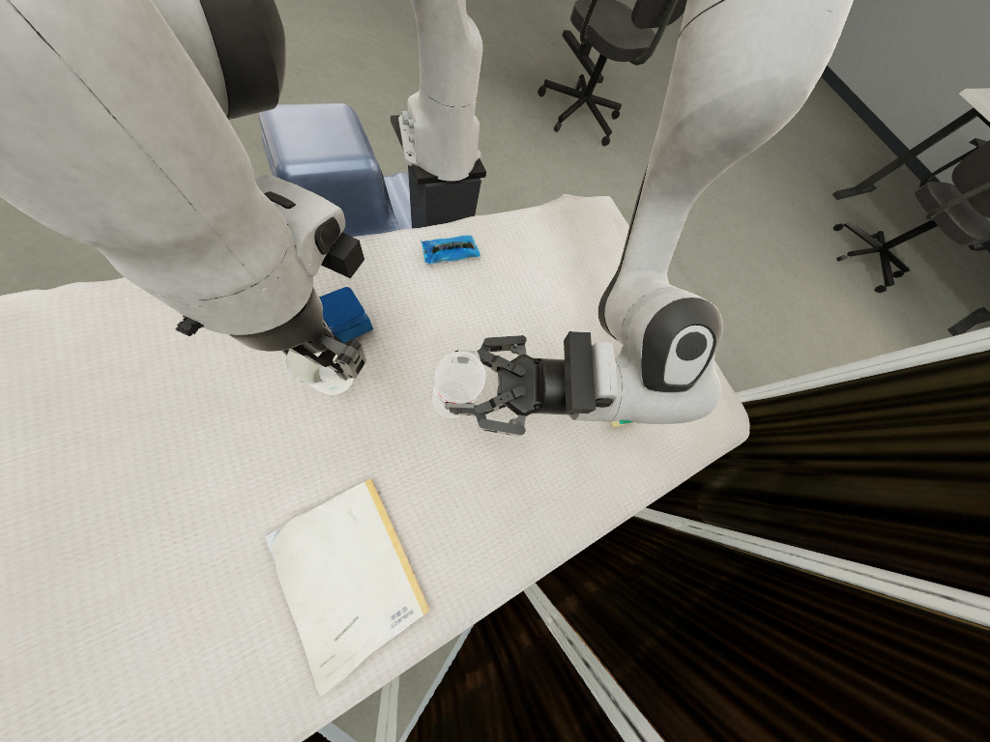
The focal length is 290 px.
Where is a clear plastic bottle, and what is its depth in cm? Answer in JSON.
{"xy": [468, 379], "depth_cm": 32.8}
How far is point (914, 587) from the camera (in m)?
0.476
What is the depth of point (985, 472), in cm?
45.8
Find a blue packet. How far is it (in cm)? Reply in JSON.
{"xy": [429, 249], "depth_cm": 58.4}
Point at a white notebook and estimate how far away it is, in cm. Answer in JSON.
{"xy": [342, 551], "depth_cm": 40.9}
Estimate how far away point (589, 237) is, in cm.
73.0
